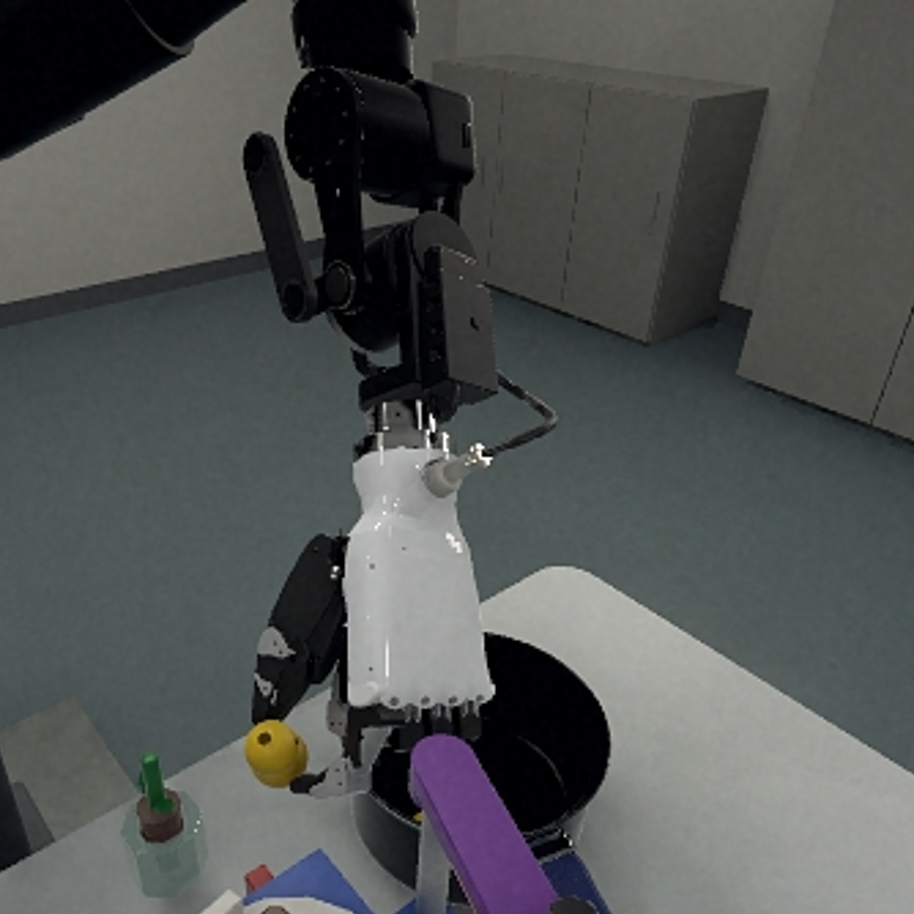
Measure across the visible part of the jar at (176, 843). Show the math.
True size ≈ 4.7 cm
Opposite edges: (126, 855), (205, 837)
Size in the image = sqrt((205 - 126)^2 + (855 - 837)^2) = 81 px
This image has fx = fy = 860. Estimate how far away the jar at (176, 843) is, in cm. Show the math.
Distance = focal length * true size / size in the image = 860 * 4.7 / 81 = 49.9 cm
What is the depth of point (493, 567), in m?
2.039
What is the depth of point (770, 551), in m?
2.114
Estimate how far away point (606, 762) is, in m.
0.530
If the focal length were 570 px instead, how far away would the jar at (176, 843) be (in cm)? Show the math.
Distance = focal length * true size / size in the image = 570 * 4.7 / 81 = 33.1 cm
